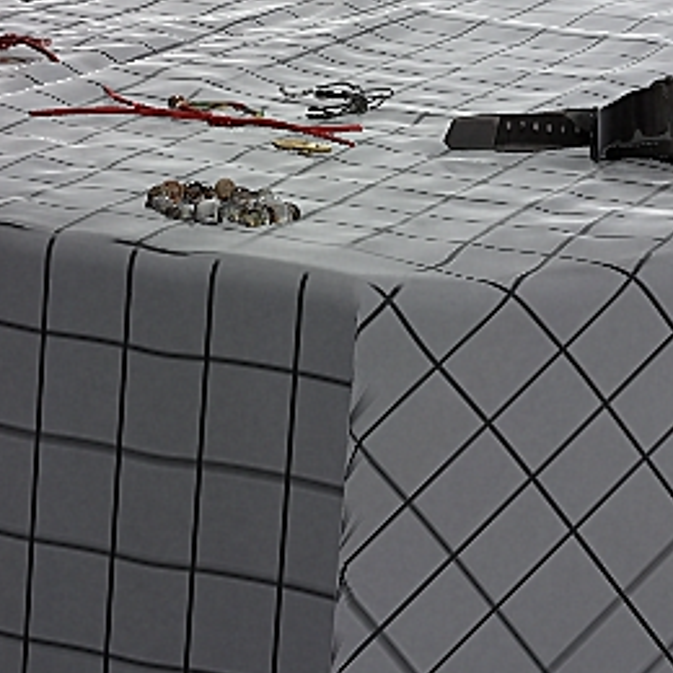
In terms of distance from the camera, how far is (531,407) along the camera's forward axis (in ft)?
5.14

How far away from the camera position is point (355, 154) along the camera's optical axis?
1777 mm

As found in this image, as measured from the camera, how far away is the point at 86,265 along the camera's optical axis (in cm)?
155.3

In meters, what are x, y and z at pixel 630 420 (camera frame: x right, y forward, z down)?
(0.127, 1.592, 0.036)

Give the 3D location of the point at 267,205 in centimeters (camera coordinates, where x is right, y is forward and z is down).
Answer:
(-3.0, 160.0, -5.7)

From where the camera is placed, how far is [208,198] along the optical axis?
1.64 metres

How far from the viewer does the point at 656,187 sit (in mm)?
1755

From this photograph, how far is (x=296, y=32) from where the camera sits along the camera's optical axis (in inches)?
83.86

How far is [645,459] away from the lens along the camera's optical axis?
5.251ft

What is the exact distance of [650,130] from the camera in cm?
175.1

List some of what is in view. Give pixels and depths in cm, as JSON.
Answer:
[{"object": "beaded bracelet", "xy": [200, 210], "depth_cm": 158.8}]
